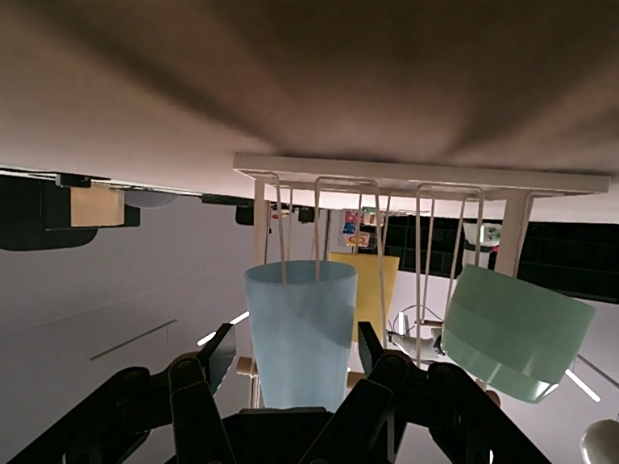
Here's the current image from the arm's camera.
is the point at <315, 416> behind the white wire cup rack at <509, 253> depth-wise
(A) No
(B) Yes
Answer: A
How far off is the point at <334, 68> from whoever took this picture?
(A) 3.1 inches
(B) 2.2 inches
(C) 4.3 inches
Answer: B
How far away from the viewer does the point at <198, 370> sit?
(A) 7.4 inches
(B) 3.8 inches
(C) 14.4 inches
(D) 28.1 inches
Answer: B
Which of the point at <75, 148> or the point at <383, 165> is the shorter distance from the camera?
(A) the point at <383, 165>
(B) the point at <75, 148>
Answer: A
Find the distance between the green cup at <501, 333> and the camera.
(A) 7.7 inches
(B) 3.5 inches
(C) 2.4 inches
(D) 5.2 inches
Answer: D
What's the depth to the point at <535, 337>?
(A) 10.4 inches
(B) 4.9 inches
Answer: B
Is the camera more than 7 inches away from the point at <363, 167>?
(A) No
(B) Yes
Answer: A
